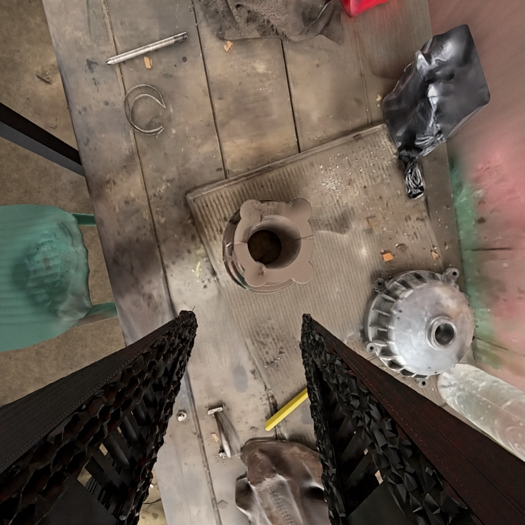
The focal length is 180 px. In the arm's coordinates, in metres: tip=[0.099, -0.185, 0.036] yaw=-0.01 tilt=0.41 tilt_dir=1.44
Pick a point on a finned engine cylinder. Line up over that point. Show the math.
Finned engine cylinder: at (281, 277)
Spot straight below the gripper: (247, 283)
Gap right in the image ≈ 0.036 m
Gap up in the image ≈ 0.014 m
Image right, in the arm's axes = (cos(yaw), sin(yaw)) = (cos(-0.01), sin(-0.01)) = (1.000, -0.010)
Image up, in the arm's axes = (-sin(yaw), cos(yaw)) = (0.010, 1.000)
Move = gap right × image right + gap up × image up = 0.036 × (1.000, -0.010) + 0.014 × (0.010, 1.000) = (0.036, 0.014) m
Target = tip + move = (0.099, -0.185) + (0.036, 0.014) = (0.135, -0.171) m
Distance to move = √(0.036² + 0.014²) = 0.039 m
Lined up before moving (within 0.02 m)? 0.039 ≥ 0.02, so no
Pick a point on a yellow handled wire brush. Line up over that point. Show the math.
Yellow handled wire brush: at (270, 424)
Spot straight below the gripper: (247, 283)
Gap right in the image ≈ 0.054 m
Gap up in the image ≈ -0.252 m
Image right, in the arm's axes = (cos(yaw), sin(yaw)) = (cos(-0.01), sin(-0.01)) = (1.000, -0.010)
Image up, in the arm's axes = (-sin(yaw), cos(yaw)) = (0.010, 1.000)
Move = gap right × image right + gap up × image up = 0.054 × (1.000, -0.010) + (-0.252) × (0.010, 1.000) = (0.051, -0.253) m
Target = tip + move = (0.099, -0.185) + (0.051, -0.253) = (0.150, -0.438) m
Distance to move = √(0.051² + (-0.253)²) = 0.258 m
Lined up before moving (within 0.02 m)? 0.258 ≥ 0.02, so no
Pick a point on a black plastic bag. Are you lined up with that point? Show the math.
Black plastic bag: at (418, 103)
Spot straight below the gripper: (247, 283)
Gap right in the image ≈ 0.232 m
Gap up in the image ≈ 0.270 m
Image right, in the arm's axes = (cos(yaw), sin(yaw)) = (cos(-0.01), sin(-0.01)) = (1.000, -0.010)
Image up, in the arm's axes = (-sin(yaw), cos(yaw)) = (0.010, 1.000)
Move = gap right × image right + gap up × image up = 0.232 × (1.000, -0.010) + 0.270 × (0.010, 1.000) = (0.235, 0.268) m
Target = tip + move = (0.099, -0.185) + (0.235, 0.268) = (0.334, 0.083) m
Distance to move = √(0.235² + 0.268²) = 0.356 m
Lined up (within 0.02 m)? 0.356 ≥ 0.02, so no
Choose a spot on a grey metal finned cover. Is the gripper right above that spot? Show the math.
Grey metal finned cover: at (414, 330)
Spot straight below the gripper: (247, 283)
Gap right in the image ≈ 0.273 m
Gap up in the image ≈ -0.069 m
Image right, in the arm's axes = (cos(yaw), sin(yaw)) = (cos(-0.01), sin(-0.01)) = (1.000, -0.010)
Image up, in the arm's axes = (-sin(yaw), cos(yaw)) = (0.010, 1.000)
Move = gap right × image right + gap up × image up = 0.273 × (1.000, -0.010) + (-0.069) × (0.010, 1.000) = (0.272, -0.072) m
Target = tip + move = (0.099, -0.185) + (0.272, -0.072) = (0.371, -0.257) m
Distance to move = √(0.272² + (-0.072)²) = 0.281 m
Lined up (within 0.02 m)? 0.281 ≥ 0.02, so no
